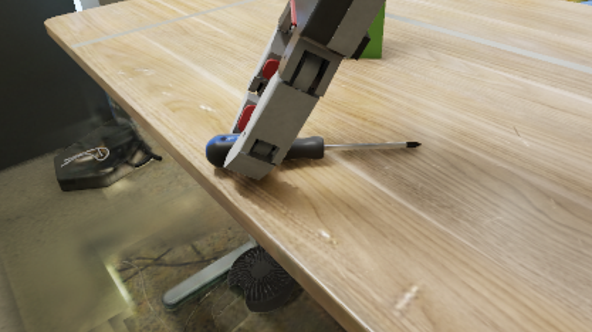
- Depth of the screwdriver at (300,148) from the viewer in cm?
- 45.7 cm
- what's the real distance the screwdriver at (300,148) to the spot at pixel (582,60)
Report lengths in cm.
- 42.6 cm
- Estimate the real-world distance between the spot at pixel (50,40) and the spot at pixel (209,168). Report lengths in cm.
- 188.2 cm
